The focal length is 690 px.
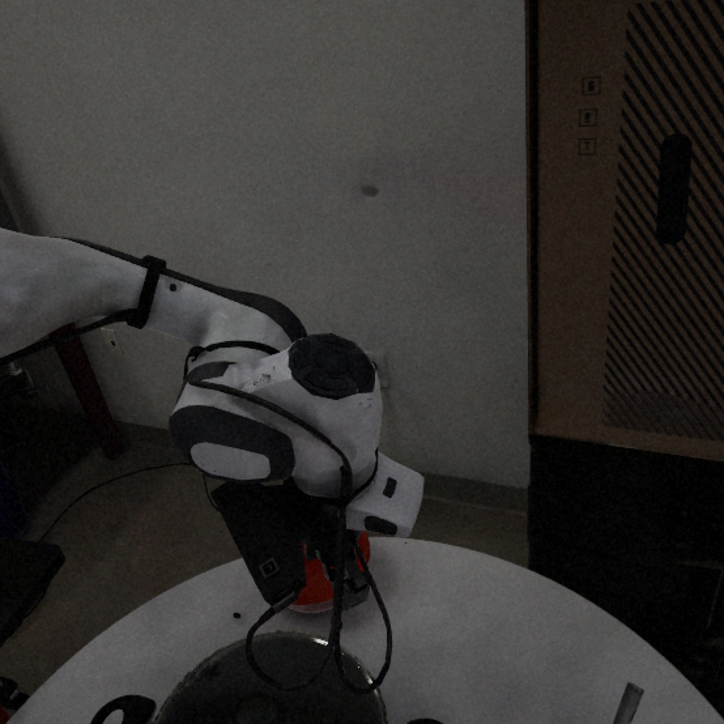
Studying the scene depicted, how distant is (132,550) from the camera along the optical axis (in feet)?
6.879

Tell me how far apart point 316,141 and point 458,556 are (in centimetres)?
102.2

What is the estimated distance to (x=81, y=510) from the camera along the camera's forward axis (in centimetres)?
228.8

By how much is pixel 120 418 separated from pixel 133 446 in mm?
117

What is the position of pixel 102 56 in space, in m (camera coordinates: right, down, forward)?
(-0.631, -0.741, 1.687)

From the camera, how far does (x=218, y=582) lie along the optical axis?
3.265 ft

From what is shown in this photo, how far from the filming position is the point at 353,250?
1.723 meters

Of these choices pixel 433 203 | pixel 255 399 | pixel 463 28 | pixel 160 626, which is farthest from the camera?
pixel 433 203

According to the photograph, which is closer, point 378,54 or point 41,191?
point 378,54

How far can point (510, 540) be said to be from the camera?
1.926 m

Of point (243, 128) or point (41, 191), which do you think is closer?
point (243, 128)

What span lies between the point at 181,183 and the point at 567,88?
1.367 m

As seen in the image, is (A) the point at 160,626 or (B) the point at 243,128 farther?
(B) the point at 243,128

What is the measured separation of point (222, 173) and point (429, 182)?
53.9 centimetres

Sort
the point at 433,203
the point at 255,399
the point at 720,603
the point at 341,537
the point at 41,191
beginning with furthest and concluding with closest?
1. the point at 41,191
2. the point at 433,203
3. the point at 720,603
4. the point at 341,537
5. the point at 255,399

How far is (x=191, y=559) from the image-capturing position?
2.031 meters

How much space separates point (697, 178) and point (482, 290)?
40.12 inches

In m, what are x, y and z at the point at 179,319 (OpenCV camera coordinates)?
(-0.168, -0.039, 0.634)

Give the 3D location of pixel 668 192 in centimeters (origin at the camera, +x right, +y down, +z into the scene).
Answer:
(27.9, -15.4, 64.7)

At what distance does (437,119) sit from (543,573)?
923mm

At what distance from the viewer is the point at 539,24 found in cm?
61.0

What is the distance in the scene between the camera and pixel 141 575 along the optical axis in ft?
6.583

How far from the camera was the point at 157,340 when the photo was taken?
7.188 ft
